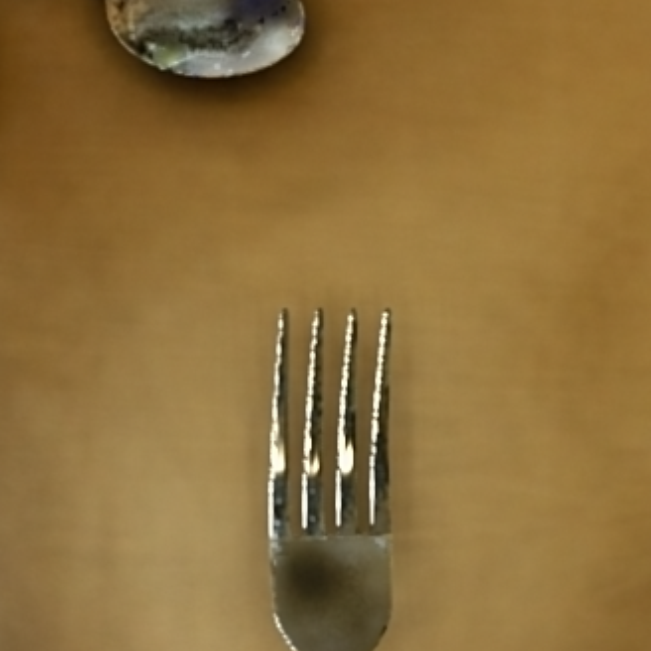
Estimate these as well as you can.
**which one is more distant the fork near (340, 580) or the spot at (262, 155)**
the spot at (262, 155)

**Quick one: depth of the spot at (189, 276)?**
~195 mm

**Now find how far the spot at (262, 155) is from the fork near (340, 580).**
~109 mm

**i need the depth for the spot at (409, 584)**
~187 mm

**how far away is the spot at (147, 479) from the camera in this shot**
~192 mm

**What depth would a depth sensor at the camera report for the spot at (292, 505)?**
~190 mm

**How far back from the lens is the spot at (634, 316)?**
~188 mm

